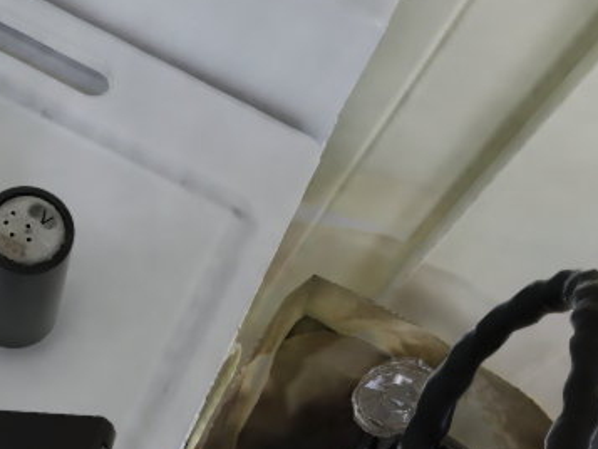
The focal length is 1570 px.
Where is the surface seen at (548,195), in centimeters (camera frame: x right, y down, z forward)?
(14.3, -1.7, 90.1)

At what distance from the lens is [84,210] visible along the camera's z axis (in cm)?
73.5

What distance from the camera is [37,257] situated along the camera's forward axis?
62.3cm

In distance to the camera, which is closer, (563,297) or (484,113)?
(563,297)

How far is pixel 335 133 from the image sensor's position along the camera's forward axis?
97.4 centimetres

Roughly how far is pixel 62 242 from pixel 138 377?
0.348ft

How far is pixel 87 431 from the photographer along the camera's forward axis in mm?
478

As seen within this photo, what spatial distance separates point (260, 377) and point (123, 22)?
0.994 ft

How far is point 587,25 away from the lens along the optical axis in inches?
30.94

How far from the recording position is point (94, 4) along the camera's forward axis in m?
0.774

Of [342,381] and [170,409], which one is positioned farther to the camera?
[342,381]

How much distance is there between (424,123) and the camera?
3.035 feet

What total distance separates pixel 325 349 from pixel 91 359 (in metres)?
0.278

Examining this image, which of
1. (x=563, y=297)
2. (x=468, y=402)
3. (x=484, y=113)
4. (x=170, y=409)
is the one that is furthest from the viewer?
(x=468, y=402)

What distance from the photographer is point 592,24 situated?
2.569 ft

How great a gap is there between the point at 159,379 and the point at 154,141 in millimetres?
118

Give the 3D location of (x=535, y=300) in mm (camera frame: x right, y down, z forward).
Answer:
(62, 20, 412)

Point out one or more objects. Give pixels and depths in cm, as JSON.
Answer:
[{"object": "black cylindrical shaker", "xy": [20, 221], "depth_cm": 62.6}]
